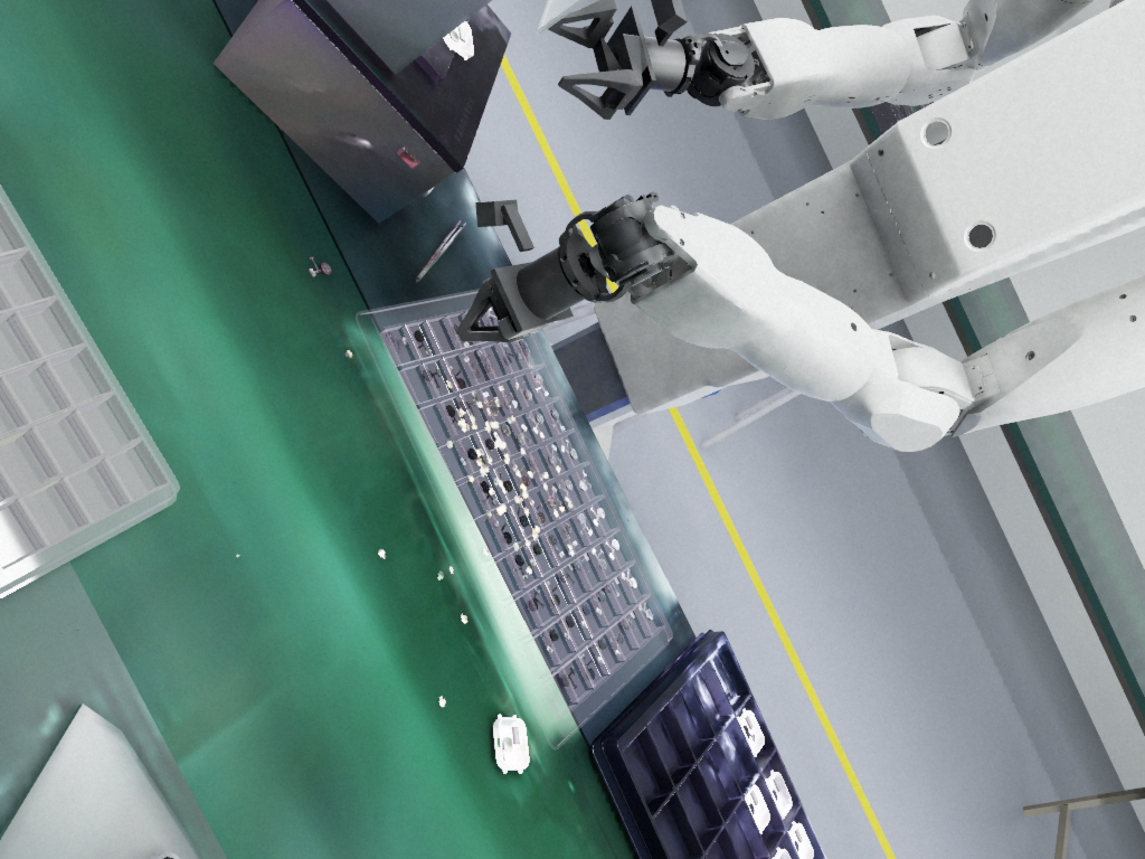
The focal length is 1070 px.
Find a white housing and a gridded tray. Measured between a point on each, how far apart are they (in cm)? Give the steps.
White housing: pixel (507, 748), depth ~ 97.2 cm
Gridded tray: pixel (409, 369), depth ~ 105.0 cm
Gap across the image ~ 36.4 cm
Depth gap = 105.0 - 97.2 = 7.8 cm
Straight-line distance = sqrt(gap across the image**2 + depth gap**2) = sqrt(36.4**2 + 7.8**2) = 37.2 cm
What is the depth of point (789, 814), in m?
1.28
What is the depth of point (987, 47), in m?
1.41
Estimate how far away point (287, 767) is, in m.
0.79
